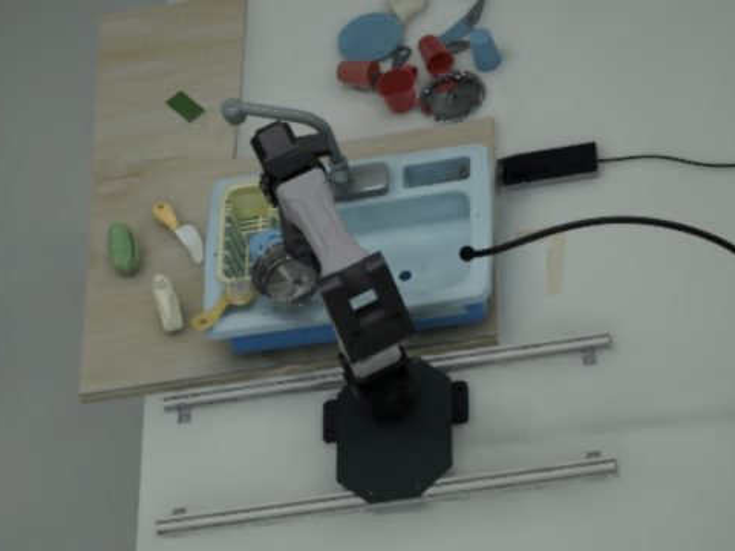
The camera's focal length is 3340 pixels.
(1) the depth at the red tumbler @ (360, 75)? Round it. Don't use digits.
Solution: Four hundred eighty-five centimetres
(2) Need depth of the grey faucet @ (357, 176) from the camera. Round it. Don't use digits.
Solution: Four hundred sixty-one centimetres
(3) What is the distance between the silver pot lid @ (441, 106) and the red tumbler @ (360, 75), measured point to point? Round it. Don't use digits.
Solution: Thirteen centimetres
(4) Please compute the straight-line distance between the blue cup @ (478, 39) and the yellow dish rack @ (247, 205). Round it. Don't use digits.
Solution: Forty-three centimetres
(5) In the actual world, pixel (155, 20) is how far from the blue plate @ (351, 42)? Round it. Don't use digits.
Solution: Thirty-two centimetres
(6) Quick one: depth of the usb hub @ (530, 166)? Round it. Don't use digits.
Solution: Four hundred sixty-nine centimetres
